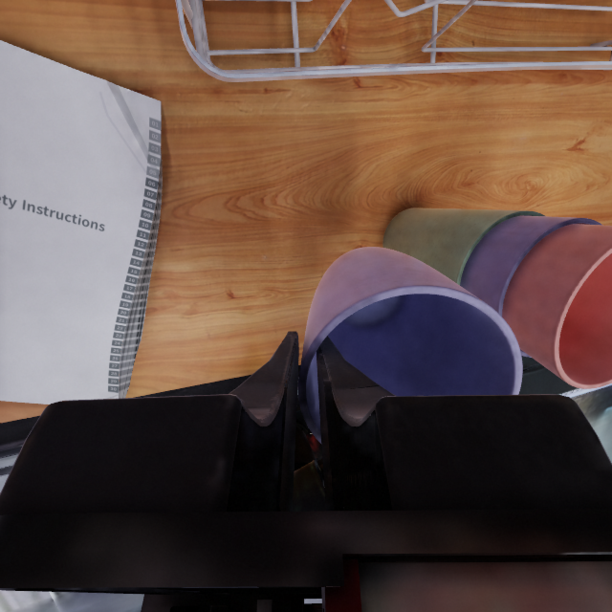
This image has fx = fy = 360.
Query: how far is the purple cup at (497, 245) off the gripper centerline, left or right?
Result: 116 millimeters to the right
Query: Quick sanity check: is the white dish rack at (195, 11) closer than 300 millimeters to the end effector tips? (Y/N)
Result: Y
Query: Tell me the along-axis distance from the gripper's tips to the purple cup at (497, 245).
Result: 79 millimeters
